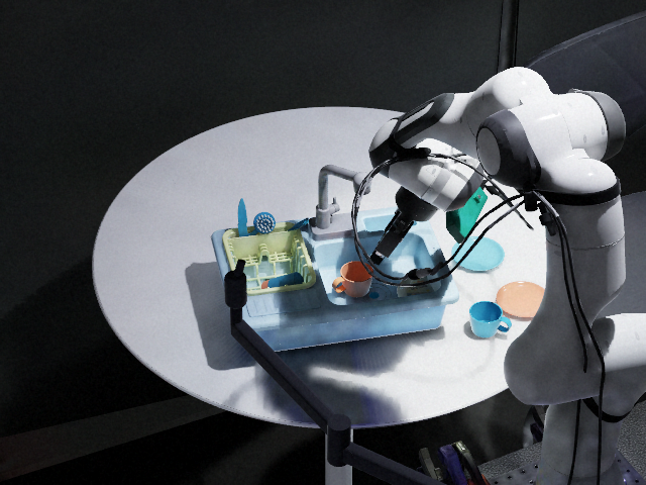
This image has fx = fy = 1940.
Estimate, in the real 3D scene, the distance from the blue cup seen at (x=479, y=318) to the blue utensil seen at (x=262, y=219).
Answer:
approximately 1.4 ft
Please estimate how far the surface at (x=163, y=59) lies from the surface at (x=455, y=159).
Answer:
approximately 4.0 ft
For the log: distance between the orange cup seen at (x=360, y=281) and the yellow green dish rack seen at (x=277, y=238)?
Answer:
approximately 0.6 ft
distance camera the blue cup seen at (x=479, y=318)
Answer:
approximately 11.3 ft
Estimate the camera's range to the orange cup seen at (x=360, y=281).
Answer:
approximately 11.1 ft
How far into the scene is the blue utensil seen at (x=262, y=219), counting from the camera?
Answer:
approximately 11.3 ft
